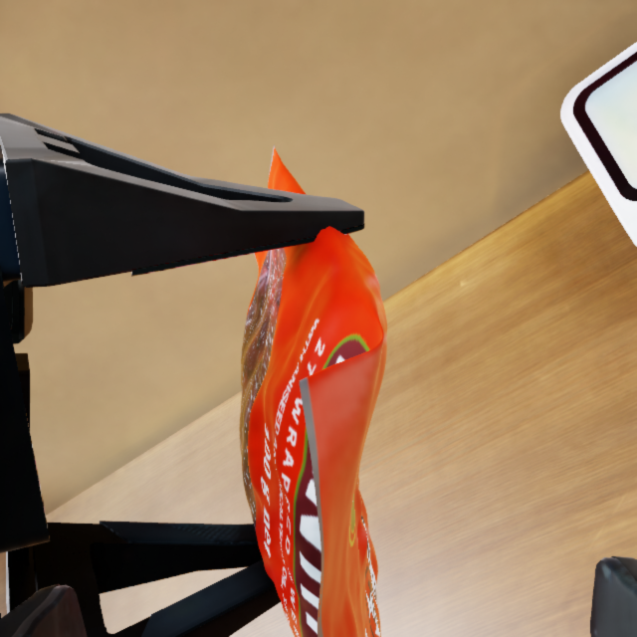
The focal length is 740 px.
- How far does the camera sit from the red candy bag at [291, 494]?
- 13.4 cm
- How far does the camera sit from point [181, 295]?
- 58.7 cm
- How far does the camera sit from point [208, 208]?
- 13.7 cm
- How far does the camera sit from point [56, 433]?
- 71.1 cm
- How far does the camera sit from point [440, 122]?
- 48.4 cm
